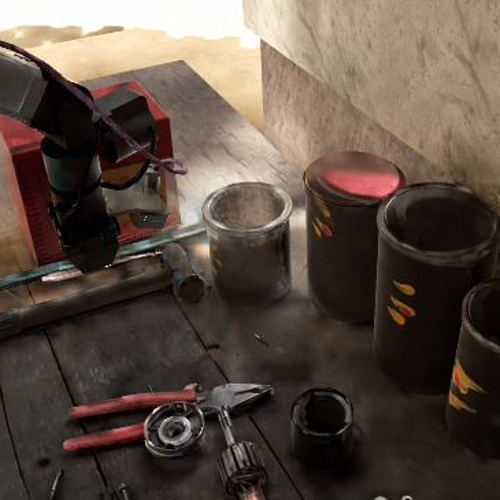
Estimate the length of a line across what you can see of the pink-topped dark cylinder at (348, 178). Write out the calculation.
Actual size ≈ 10.3 cm
Edge pixels: (305, 178), (399, 178)
Apparent size = 399 − 305 = 94 px
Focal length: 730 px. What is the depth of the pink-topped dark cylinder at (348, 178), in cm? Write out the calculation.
Distance = focal length × actual size ÷ apparent size = 730 × 10.3 ÷ 94 = 80.0 cm
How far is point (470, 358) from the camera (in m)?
0.663
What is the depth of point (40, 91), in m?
0.717
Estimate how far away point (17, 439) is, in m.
0.717
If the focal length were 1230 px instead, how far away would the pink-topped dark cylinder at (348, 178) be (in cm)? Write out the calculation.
Distance = focal length × actual size ÷ apparent size = 1230 × 10.3 ÷ 94 = 134.8 cm
